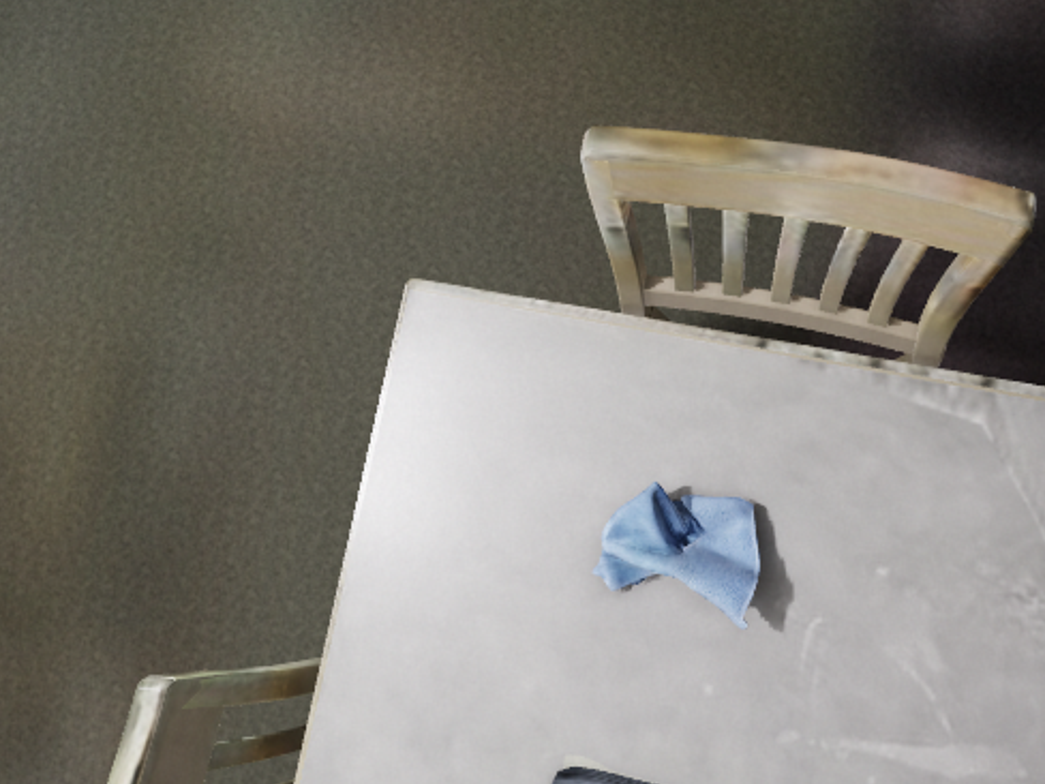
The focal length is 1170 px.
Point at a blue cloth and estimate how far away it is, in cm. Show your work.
Pixel: (697, 523)
Opposite edges: (604, 530), (759, 567)
Apparent span = √((759 - 604)² + (567 - 530)²) = 159 px
Actual span ≈ 15.5 cm
Depth = focal length × actual span / apparent span = 1170 × 15.5 / 159 = 114.1 cm
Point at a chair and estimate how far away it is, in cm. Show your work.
Pixel: (945, 217)
Opposite edges: (593, 207), (993, 276)
Apparent span = √((993 - 593)² + (276 - 207)²) = 406 px
Actual span ≈ 41.7 cm
Depth = focal length × actual span / apparent span = 1170 × 41.7 / 406 = 120.2 cm
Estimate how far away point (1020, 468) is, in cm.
115.4
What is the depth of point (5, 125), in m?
2.27
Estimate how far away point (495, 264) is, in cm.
206.4
